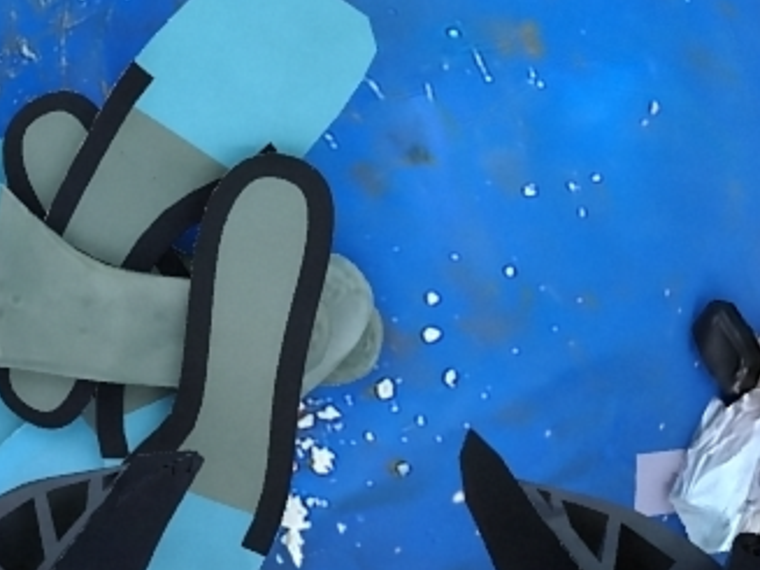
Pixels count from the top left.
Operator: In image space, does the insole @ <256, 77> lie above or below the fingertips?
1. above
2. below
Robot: 1
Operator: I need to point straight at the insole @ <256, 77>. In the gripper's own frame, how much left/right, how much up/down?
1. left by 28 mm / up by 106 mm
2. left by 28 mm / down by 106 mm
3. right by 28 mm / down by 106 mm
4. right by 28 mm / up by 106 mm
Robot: 1
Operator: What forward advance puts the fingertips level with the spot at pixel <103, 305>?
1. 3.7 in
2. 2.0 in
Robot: 1
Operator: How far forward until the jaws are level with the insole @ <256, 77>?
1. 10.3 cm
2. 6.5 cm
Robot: 1
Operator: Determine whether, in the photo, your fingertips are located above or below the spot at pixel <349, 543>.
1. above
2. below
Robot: 1
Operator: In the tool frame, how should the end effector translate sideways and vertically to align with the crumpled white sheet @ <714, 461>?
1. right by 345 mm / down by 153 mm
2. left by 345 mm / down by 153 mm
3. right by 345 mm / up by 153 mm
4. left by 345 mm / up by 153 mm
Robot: 1
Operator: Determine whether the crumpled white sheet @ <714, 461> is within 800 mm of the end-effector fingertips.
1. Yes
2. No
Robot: 1
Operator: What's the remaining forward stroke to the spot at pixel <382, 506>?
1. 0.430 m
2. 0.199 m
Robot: 2
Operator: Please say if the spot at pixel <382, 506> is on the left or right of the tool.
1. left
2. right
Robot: 2
